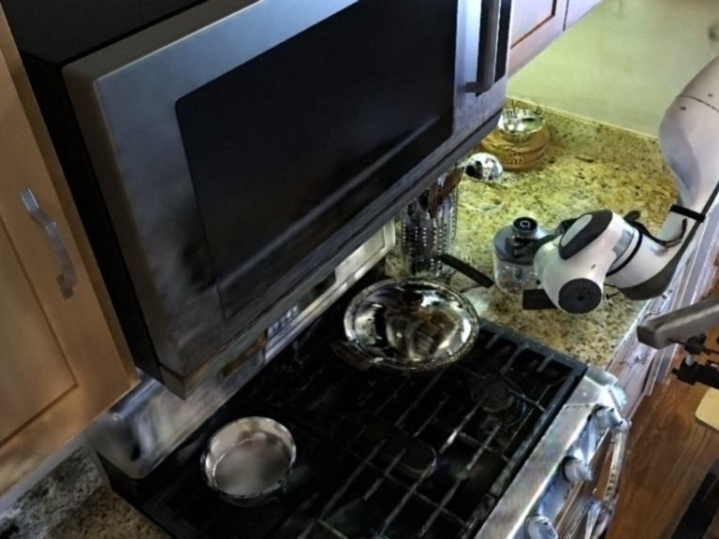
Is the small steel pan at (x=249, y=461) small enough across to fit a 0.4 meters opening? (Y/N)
Y
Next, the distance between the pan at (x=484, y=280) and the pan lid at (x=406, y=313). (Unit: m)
0.19
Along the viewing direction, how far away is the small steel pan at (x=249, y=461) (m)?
1.34
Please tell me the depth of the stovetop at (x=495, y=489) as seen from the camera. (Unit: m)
1.28
